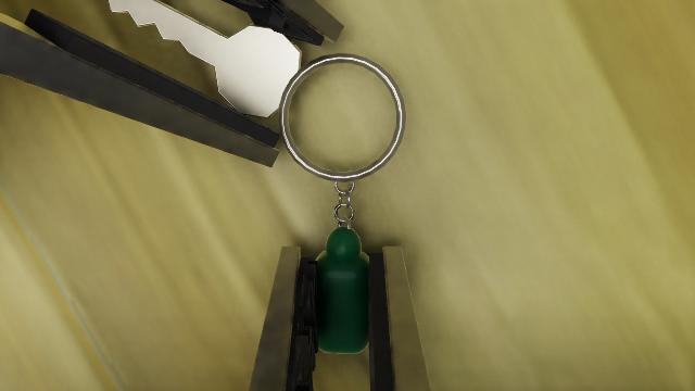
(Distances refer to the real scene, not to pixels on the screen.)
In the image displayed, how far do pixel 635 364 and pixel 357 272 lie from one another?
0.071 metres

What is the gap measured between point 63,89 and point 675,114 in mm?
129

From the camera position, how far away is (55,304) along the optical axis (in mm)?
156

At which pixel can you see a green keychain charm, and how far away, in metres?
(343,318), 0.143 metres

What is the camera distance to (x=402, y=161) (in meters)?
0.153

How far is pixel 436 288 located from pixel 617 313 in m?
0.043

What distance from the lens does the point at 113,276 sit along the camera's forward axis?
15.5 centimetres

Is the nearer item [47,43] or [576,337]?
[47,43]

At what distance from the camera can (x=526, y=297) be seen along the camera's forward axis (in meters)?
0.155

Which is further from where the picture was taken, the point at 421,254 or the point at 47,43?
the point at 421,254

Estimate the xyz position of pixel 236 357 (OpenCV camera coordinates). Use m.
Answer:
(-0.026, 0.038, 0.156)

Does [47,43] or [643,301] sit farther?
[643,301]

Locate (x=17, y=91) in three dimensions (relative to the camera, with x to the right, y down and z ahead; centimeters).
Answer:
(-7.6, -2.4, 15.3)

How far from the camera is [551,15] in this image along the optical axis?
151mm

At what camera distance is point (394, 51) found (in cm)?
15.2

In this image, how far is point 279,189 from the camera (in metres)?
0.154

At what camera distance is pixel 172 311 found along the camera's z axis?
15.6cm

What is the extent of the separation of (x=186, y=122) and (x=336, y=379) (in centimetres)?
7.3
